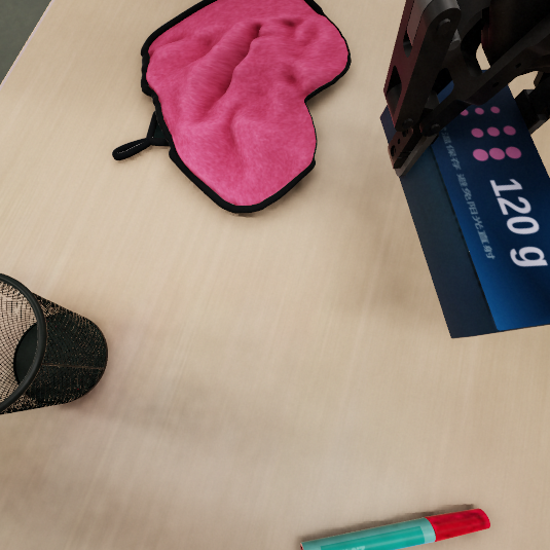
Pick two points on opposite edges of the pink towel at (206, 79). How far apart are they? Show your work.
Actual span ≈ 19.4 cm
Edges: (141, 57), (311, 116)
Span in the image = sqrt((311 - 141)^2 + (116 - 57)^2) = 180 px
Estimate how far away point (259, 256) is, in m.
0.317
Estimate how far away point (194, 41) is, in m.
0.359
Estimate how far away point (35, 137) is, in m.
0.346
